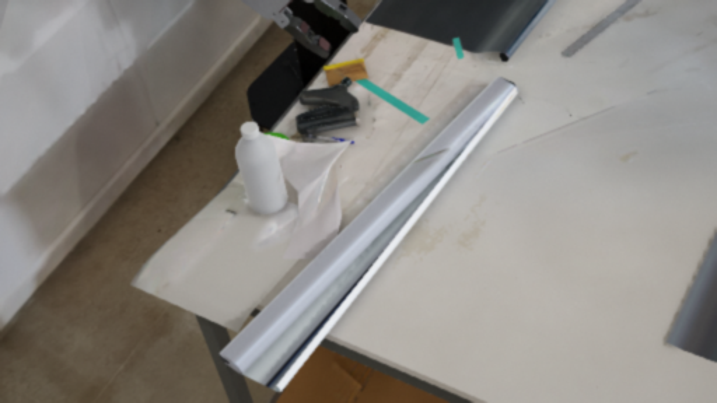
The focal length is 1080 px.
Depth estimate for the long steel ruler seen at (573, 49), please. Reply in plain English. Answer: The long steel ruler seen at (573, 49) appears at a camera distance of 2.58 m.
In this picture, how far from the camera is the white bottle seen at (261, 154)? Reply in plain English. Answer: Looking through the camera, the white bottle seen at (261, 154) is about 2.22 m away.
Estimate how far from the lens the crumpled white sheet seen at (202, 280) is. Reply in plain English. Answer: The distance between the lens and the crumpled white sheet seen at (202, 280) is 2.24 m.
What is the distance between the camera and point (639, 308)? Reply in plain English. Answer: Along the camera's viewing axis, point (639, 308) is 2.08 m out.
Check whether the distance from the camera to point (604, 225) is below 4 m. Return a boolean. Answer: True
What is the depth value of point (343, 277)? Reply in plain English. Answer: Seen from the camera, point (343, 277) lies at a depth of 2.21 m.
